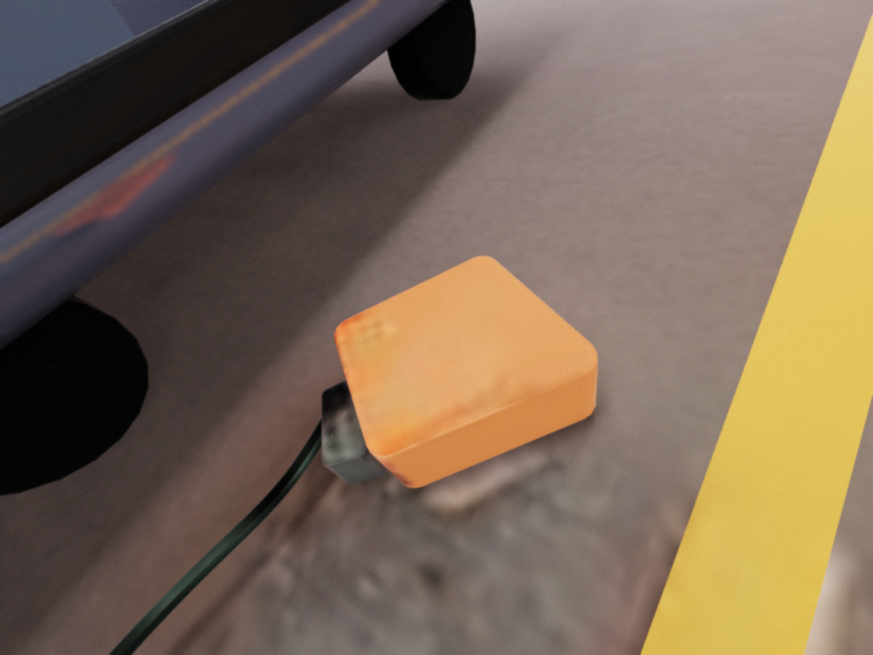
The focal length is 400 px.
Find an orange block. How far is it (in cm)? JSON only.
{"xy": [395, 410], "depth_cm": 17.2}
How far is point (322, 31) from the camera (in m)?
0.247
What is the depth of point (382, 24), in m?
0.287
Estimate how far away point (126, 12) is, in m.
0.171
